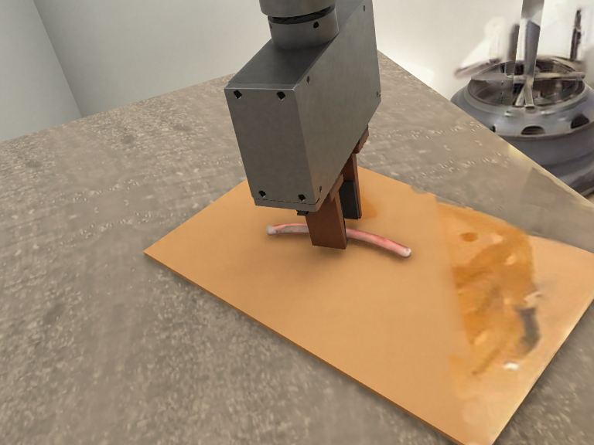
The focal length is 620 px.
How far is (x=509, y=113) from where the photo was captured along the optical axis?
6.227ft

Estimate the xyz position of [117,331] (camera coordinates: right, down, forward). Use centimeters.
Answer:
(-12.9, 7.8, 45.0)

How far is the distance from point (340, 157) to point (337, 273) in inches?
3.61

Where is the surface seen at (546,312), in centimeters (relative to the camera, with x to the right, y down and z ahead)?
(15.7, 5.7, 39.1)

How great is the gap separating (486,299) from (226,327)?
17.7cm

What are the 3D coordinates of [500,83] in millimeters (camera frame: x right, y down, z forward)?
(708, -485, 2163)

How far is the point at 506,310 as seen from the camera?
0.398 m

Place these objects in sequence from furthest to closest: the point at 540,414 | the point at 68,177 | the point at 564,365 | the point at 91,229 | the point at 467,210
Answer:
the point at 68,177, the point at 91,229, the point at 467,210, the point at 564,365, the point at 540,414

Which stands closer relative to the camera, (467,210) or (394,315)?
(394,315)

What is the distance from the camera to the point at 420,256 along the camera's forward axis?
0.452 metres

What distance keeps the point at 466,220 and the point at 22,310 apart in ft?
1.154

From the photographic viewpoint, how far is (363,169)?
55.6cm

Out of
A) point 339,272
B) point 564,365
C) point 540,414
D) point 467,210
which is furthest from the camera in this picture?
point 467,210

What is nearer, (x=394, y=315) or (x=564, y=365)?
(x=564, y=365)

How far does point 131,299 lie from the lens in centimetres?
47.5

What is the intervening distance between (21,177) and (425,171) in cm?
42.4

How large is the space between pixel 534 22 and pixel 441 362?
5.701 ft

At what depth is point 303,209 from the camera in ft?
1.253

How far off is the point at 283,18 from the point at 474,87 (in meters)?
1.840

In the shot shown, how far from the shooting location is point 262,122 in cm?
35.2

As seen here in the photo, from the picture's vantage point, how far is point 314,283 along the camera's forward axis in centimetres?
44.8

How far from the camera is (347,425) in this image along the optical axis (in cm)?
35.5

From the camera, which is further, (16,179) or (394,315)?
(16,179)
